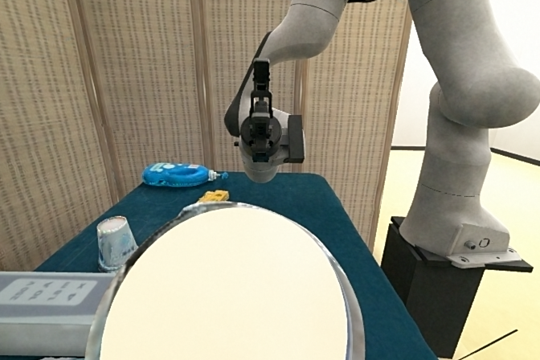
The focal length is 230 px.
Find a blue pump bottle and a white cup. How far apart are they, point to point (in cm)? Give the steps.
Blue pump bottle: pixel (184, 171), depth ≈ 82.5 cm
White cup: pixel (106, 231), depth ≈ 43.4 cm
Offset in the image plane ≈ 8.8 cm
Depth offset = 82.5 − 43.4 = 39.1 cm
Total distance = √(offset in the image plane² + depth offset²) = √(8.8² + 39.1²) = 40.1 cm
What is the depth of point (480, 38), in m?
0.389
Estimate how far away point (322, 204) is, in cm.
72.5
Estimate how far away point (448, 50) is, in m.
0.415
